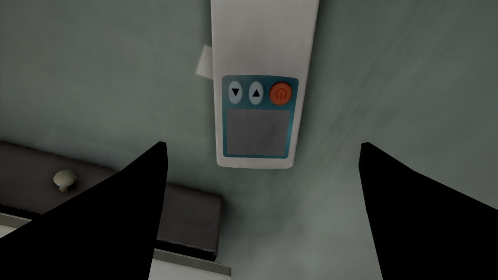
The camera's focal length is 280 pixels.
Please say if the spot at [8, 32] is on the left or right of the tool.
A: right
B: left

B

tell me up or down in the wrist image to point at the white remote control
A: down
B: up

B

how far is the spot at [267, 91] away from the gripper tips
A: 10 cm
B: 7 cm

B

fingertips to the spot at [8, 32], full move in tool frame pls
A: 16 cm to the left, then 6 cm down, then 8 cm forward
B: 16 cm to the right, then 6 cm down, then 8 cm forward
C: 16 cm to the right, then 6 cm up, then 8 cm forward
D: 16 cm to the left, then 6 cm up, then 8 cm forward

D

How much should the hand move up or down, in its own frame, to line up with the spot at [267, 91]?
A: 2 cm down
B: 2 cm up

B

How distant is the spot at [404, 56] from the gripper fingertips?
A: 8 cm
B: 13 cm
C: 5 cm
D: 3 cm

B

